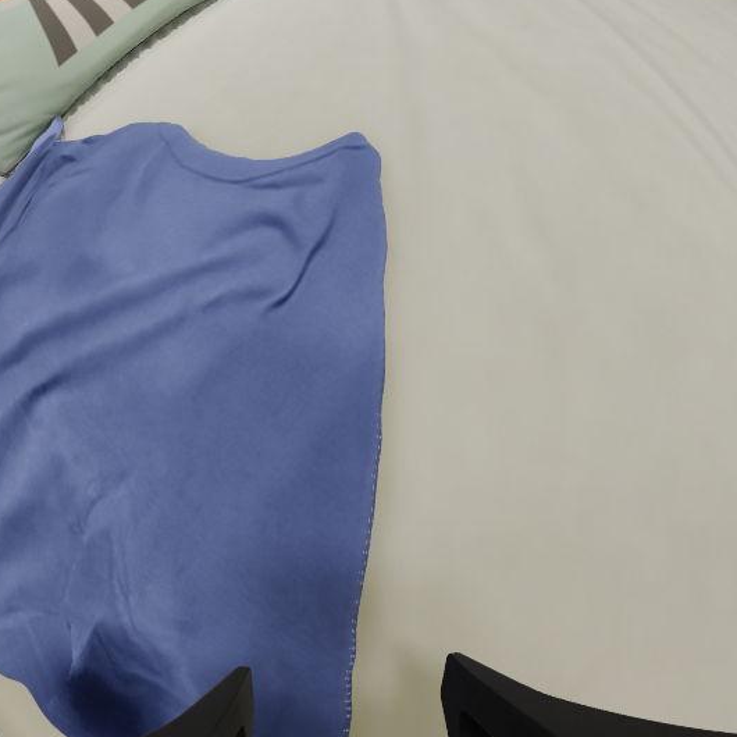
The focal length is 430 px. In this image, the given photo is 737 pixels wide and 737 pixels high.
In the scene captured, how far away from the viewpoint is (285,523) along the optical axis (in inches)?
5.56

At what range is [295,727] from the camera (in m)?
0.113

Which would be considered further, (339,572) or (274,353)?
(274,353)

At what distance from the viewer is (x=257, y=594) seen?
13.3 centimetres

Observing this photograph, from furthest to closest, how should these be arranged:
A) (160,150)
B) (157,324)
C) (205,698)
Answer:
(160,150)
(157,324)
(205,698)

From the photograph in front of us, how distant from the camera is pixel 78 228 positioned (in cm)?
21.9

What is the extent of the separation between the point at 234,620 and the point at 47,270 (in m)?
0.228

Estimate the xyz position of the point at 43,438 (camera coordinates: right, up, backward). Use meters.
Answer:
(-0.157, -0.034, -0.167)

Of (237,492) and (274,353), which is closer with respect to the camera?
(237,492)

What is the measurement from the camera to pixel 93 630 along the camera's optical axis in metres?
0.132

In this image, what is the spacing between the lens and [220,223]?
20.2 centimetres

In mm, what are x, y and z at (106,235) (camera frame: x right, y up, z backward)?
(-149, 79, -211)

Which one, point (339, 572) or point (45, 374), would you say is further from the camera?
point (45, 374)

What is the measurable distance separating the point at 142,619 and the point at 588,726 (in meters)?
0.158

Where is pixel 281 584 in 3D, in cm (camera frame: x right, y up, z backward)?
(-2.8, -7.4, -13.3)

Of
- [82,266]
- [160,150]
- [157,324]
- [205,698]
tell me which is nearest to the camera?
[205,698]

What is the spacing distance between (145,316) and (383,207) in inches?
4.87

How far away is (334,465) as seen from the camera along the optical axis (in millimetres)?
148

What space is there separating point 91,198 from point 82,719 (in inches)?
11.81

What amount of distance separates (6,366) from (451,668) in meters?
0.262

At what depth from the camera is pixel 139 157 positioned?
0.236m

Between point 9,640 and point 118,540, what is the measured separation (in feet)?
0.331

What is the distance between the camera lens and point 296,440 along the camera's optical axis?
6.02 inches
